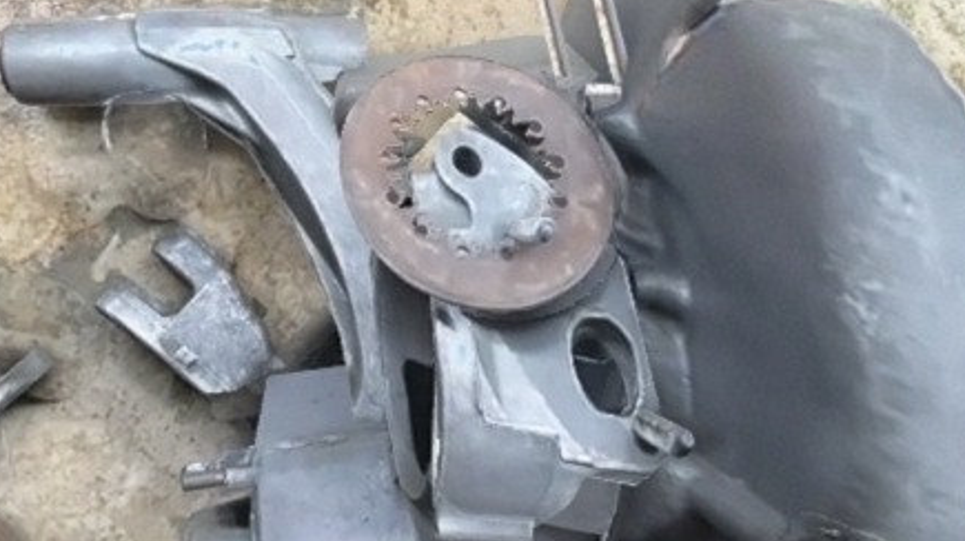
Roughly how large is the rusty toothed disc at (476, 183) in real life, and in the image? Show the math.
True size ≈ 9.0 cm
Opposite edges: (390, 270), (560, 100)
Apparent size = √((560 - 390)² + (270 - 100)²) = 240 px
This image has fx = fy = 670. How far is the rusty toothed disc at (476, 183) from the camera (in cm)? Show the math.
Distance = focal length · true size / apparent size = 670 · 9.0 / 240 = 25.1 cm
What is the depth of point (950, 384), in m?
0.155
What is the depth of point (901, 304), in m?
0.162
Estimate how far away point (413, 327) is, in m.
0.279
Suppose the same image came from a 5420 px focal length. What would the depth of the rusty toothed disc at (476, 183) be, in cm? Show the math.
Distance = focal length · true size / apparent size = 5420 · 9.0 / 240 = 203.2 cm
